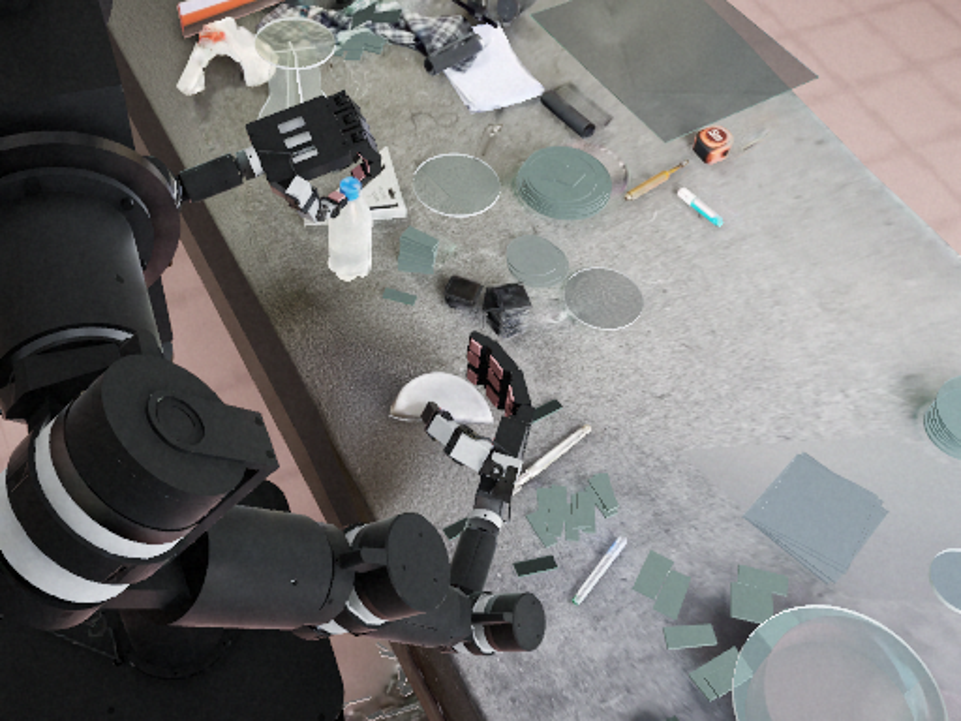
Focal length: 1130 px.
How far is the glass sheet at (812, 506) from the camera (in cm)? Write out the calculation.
Real size ≈ 15.1 cm
Edge pixels: (775, 487), (863, 532)
Size in the image = √((863 - 775)² + (532 - 487)²) = 99 px
Distance = focal length × real size / size in the image = 1130 × 15.1 / 99 = 172.4 cm
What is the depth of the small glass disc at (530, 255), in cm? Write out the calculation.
Real size ≈ 9.7 cm
Edge pixels: (506, 255), (558, 255)
Size in the image = 558 - 506 = 52 px
Distance = focal length × real size / size in the image = 1130 × 9.7 / 52 = 210.8 cm
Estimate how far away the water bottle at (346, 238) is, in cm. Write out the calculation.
Real size ≈ 7.0 cm
Edge pixels: (328, 238), (371, 238)
Size in the image = 371 - 328 = 43 px
Distance = focal length × real size / size in the image = 1130 × 7.0 / 43 = 184.0 cm
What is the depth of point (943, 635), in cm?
171.7
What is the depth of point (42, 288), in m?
0.859
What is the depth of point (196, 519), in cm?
80.0
